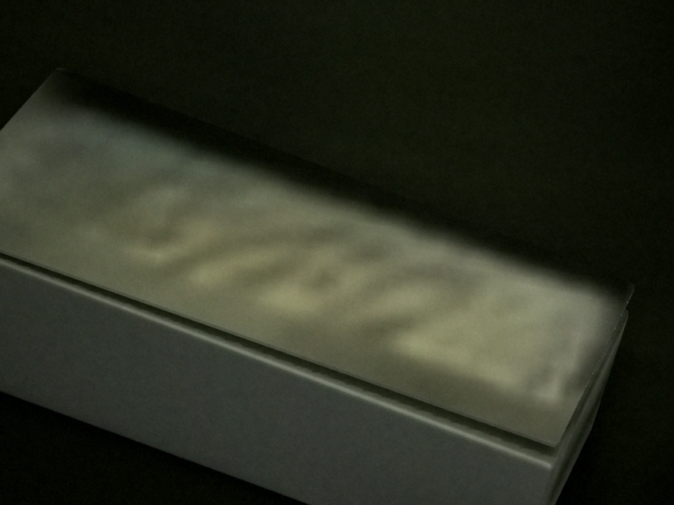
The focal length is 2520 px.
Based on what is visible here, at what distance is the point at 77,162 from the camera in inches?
18.74

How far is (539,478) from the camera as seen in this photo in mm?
447

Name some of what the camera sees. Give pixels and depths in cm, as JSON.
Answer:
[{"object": "small box", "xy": [446, 392], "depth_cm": 44.5}]

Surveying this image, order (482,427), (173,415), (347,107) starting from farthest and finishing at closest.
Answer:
(347,107)
(173,415)
(482,427)

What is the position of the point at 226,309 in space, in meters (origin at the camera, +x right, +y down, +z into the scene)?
(-0.020, 0.010, 0.455)

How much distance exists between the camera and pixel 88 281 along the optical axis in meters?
0.46

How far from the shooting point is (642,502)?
485 millimetres

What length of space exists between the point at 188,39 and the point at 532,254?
0.13 m

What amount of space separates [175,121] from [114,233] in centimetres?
3.0

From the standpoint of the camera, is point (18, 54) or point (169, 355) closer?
point (169, 355)

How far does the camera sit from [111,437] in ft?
1.61

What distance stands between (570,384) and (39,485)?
0.351ft

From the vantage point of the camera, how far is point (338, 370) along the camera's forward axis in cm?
44.8

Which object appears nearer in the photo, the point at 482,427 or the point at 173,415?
the point at 482,427

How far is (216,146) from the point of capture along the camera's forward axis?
48.0 cm

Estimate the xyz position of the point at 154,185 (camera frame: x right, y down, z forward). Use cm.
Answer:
(-3.4, -1.3, 47.3)

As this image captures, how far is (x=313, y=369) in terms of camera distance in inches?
17.87

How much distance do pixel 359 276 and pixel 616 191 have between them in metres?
0.10
